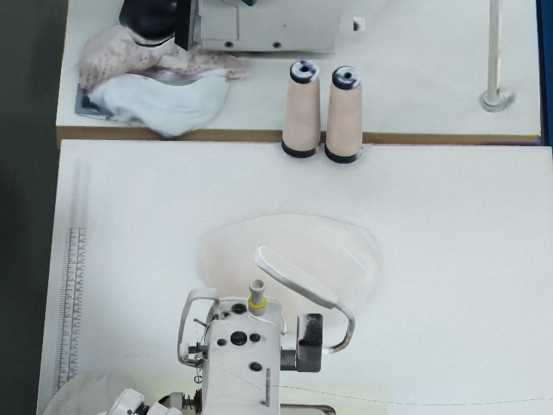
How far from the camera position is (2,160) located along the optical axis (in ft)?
14.726

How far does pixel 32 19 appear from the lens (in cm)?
469.6

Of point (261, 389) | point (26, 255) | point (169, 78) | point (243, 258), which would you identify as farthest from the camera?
point (26, 255)

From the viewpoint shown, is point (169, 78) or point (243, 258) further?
point (169, 78)

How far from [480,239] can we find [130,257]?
37.7 cm

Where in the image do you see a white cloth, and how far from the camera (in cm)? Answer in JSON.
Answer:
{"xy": [195, 104], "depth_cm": 346.2}

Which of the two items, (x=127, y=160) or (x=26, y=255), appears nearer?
(x=127, y=160)

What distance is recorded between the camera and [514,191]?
3.395 metres

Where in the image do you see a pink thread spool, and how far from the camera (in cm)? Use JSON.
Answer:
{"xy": [297, 106], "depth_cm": 337.3}

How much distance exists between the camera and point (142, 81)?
3481 mm

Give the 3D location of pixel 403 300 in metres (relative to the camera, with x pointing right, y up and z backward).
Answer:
(0.134, -0.099, -3.283)

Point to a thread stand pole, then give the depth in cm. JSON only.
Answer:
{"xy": [491, 105], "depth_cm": 347.3}

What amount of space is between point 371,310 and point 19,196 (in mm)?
1263

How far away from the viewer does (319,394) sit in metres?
3.193

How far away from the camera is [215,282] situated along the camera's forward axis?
3283 millimetres

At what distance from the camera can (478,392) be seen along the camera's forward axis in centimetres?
319.7

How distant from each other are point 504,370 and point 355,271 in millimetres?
193

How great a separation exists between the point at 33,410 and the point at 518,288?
106.4 cm

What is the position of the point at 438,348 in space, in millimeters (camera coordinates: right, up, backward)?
(169, -147, -3238)

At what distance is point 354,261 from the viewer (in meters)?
3.284
